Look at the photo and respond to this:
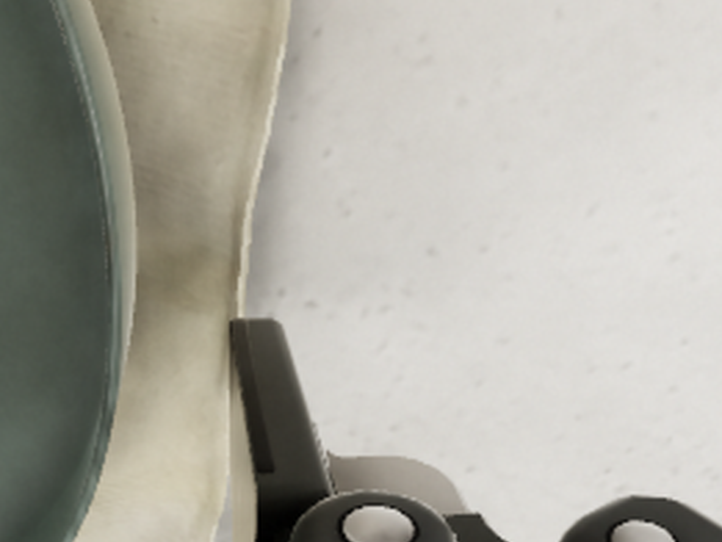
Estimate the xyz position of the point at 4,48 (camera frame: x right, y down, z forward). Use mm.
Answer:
(-66, -43, 137)

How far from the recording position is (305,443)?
6.8 cm

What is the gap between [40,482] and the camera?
16.7cm

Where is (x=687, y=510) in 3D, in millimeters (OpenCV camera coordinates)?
(26, 18, 57)

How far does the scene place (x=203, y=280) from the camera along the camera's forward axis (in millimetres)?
156

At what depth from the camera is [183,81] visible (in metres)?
0.144

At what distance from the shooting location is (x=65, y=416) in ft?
0.529

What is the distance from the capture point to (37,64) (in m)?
0.137

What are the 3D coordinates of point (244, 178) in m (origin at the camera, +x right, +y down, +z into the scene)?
(-0.021, -0.017, 0.142)

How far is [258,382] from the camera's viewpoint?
3.04 inches

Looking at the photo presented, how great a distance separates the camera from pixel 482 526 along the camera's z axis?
0.207ft

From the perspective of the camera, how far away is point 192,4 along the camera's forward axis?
0.458 ft
